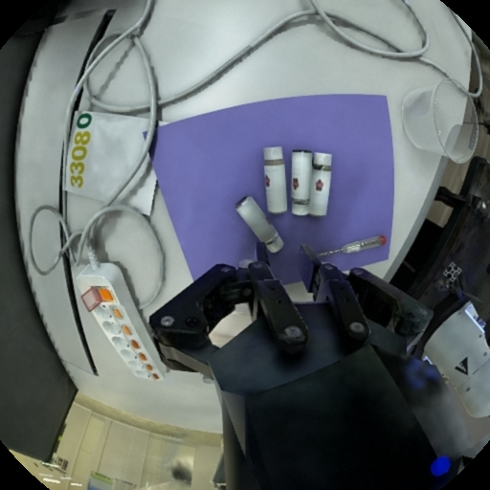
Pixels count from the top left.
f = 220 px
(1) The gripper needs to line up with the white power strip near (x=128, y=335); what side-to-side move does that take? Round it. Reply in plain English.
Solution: Seen from the wrist camera, the white power strip near (x=128, y=335) is offset from the fingertips by 0.23 metres left.
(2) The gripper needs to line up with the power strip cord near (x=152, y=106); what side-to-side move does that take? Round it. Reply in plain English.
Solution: Seen from the wrist camera, the power strip cord is offset from the fingertips by 0.13 metres left.
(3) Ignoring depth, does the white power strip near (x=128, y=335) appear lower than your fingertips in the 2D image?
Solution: Yes.
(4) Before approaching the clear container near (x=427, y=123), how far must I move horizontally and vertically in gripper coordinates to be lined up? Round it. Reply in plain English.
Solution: In the gripper's frame, pointing the fingers straight at the clear container near (x=427, y=123) calls for a shift of 0.19 metres right and 0.14 metres up.
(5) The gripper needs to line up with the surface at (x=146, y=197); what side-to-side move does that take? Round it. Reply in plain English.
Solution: Seen from the wrist camera, the surface at (x=146, y=197) is offset from the fingertips by 0.15 metres left.
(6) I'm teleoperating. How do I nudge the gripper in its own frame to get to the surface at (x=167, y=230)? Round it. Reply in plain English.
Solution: In the end effector's own frame, reaching the surface at (x=167, y=230) takes a move of 0.13 metres left, 0.02 metres down and 0.12 metres forward.
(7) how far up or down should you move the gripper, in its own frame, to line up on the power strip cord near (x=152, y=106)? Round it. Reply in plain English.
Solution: The gripper's vertical error to the power strip cord near (x=152, y=106), expressed in its own frame, is 0.14 metres up.
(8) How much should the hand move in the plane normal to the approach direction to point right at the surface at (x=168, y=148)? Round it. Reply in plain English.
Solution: In gripper coordinates, pointing the fingers straight at the surface at (x=168, y=148) calls for a shift of 0.12 metres left and 0.09 metres up.
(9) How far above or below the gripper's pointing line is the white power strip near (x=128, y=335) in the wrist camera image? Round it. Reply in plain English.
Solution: The gripper's vertical error to the white power strip near (x=128, y=335), expressed in its own frame, is 0.20 metres down.
